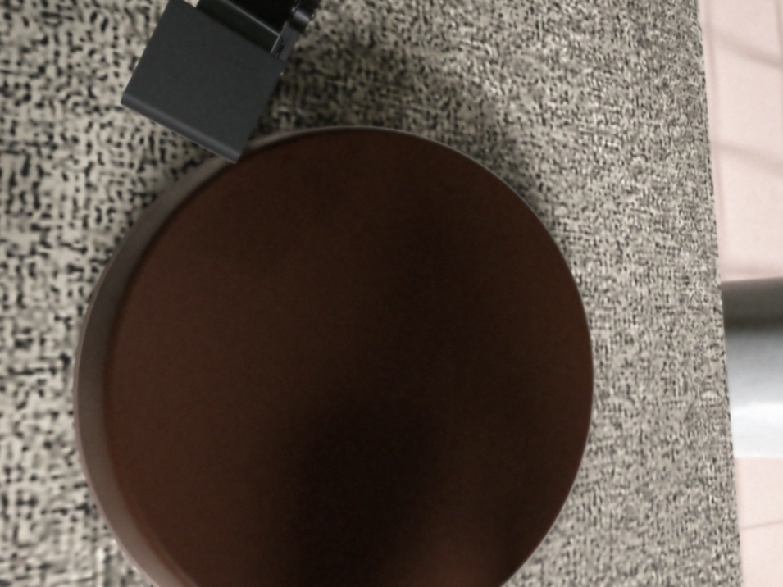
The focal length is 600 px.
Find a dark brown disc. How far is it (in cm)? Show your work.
Position in the image: (279, 309)
Endpoints: (75, 356), (593, 356)
Span in the image = 593 - 75 = 518 px
Physical span ≈ 14.7 cm
Depth = focal length * physical span / span in the image = 600 * 14.7 / 518 = 17.0 cm
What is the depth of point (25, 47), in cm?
15.3
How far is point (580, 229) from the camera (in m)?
0.237
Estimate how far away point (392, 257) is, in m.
0.173
